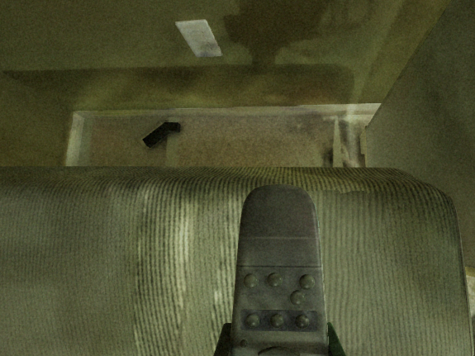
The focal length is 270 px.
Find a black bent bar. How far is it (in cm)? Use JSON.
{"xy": [159, 132], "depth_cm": 104.0}
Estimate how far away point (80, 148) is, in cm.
110.6
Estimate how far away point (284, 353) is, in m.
0.120
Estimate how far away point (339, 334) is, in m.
0.260
